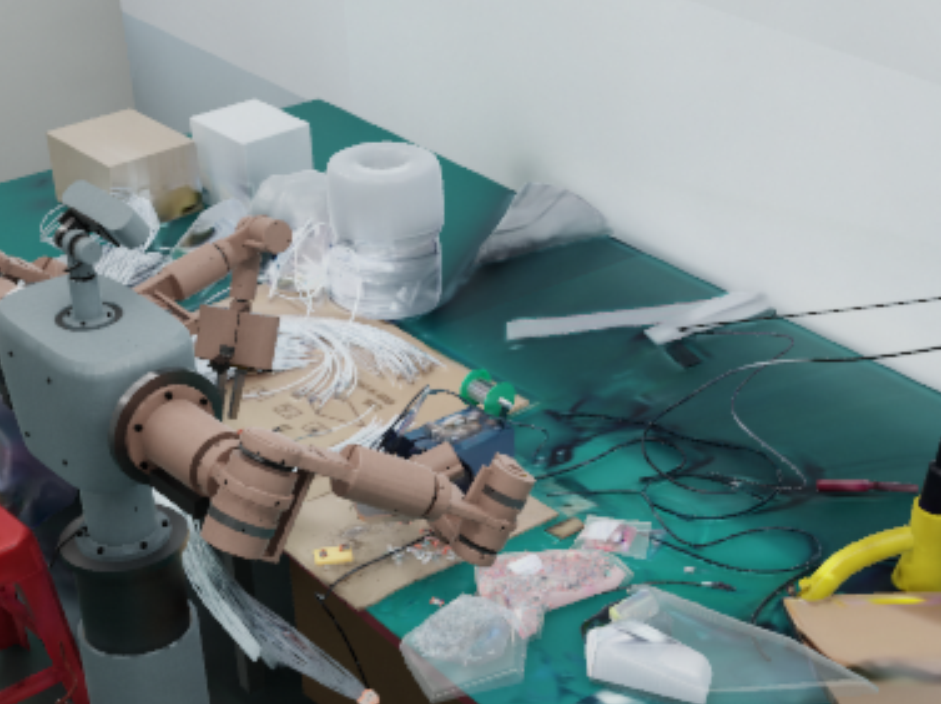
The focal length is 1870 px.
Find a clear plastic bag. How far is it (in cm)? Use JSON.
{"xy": [697, 670], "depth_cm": 276.2}
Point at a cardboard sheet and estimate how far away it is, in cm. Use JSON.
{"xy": [929, 665], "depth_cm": 281.8}
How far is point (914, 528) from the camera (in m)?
2.966
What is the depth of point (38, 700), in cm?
395.0
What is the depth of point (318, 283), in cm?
391.7
